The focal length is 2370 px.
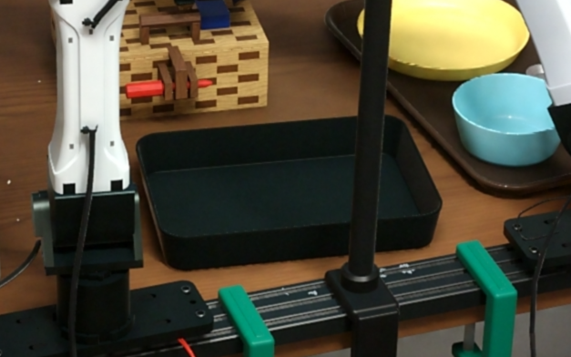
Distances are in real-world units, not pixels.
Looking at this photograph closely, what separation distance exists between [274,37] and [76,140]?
0.664 meters

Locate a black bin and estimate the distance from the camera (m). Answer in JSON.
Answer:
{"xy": [308, 207], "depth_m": 2.265}

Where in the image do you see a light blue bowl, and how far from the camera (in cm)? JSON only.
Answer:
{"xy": [486, 117], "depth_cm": 240.0}

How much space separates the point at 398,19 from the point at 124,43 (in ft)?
1.145

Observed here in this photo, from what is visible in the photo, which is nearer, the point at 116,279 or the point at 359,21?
the point at 116,279

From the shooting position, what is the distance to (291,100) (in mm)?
2440

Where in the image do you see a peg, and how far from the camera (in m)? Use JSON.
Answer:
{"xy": [139, 88], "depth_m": 2.342}

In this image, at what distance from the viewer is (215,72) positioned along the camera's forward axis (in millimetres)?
2393

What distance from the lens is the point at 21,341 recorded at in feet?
6.563

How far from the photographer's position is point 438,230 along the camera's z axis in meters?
2.243

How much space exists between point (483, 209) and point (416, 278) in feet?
0.538

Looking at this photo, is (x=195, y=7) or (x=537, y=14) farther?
(x=195, y=7)

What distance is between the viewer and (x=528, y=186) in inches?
89.71

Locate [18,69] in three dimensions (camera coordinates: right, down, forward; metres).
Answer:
(-0.279, -0.114, 2.480)

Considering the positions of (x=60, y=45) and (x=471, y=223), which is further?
(x=471, y=223)

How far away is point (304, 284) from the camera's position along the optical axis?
2.128 metres

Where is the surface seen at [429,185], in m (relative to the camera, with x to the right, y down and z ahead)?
(0.136, 0.006, 2.238)

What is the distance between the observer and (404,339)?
10.524 feet

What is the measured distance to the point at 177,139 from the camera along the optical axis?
2.301 meters

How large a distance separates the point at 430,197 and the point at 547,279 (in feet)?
0.491
